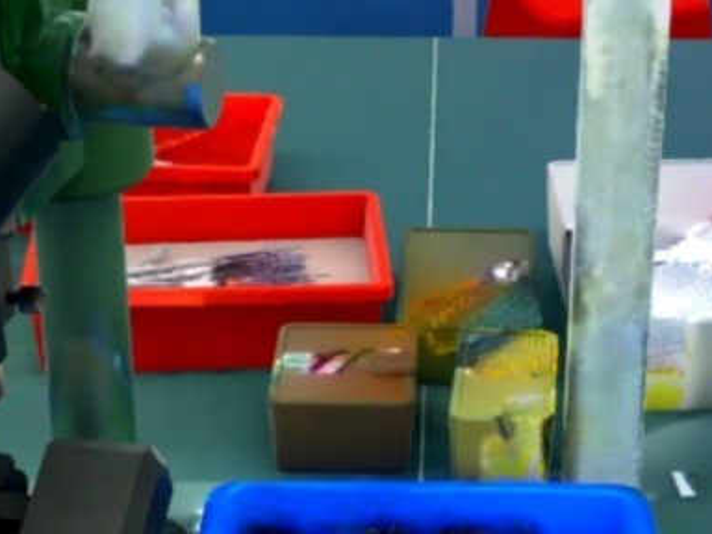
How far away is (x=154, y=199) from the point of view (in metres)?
1.177

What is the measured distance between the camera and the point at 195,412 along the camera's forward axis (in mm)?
1047

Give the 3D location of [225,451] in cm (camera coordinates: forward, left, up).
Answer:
(100.9, 7.0, -9.9)

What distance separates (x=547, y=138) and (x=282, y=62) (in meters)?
0.274

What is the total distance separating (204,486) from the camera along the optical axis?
0.977 m

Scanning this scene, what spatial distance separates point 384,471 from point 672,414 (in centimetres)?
17.2

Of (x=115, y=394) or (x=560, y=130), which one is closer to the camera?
(x=115, y=394)

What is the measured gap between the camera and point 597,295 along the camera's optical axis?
2.969 feet

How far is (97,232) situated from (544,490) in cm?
26.4

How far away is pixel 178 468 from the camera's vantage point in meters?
0.994

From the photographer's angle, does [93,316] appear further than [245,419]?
No

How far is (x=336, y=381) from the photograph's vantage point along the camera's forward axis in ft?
3.241

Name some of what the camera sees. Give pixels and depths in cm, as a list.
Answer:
- brown box (355, 416): 96.7 cm
- red tray (197, 312): 106.8 cm
- white paper scrap (690, 481): 97.6 cm
- yellow box (505, 377): 97.2 cm

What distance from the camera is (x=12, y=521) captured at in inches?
24.48

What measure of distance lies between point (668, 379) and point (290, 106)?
1.772 feet

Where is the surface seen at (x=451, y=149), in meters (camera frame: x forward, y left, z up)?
(1.402, -0.071, 0.088)

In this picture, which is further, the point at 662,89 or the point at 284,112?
the point at 284,112

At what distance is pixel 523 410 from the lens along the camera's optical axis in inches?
37.02
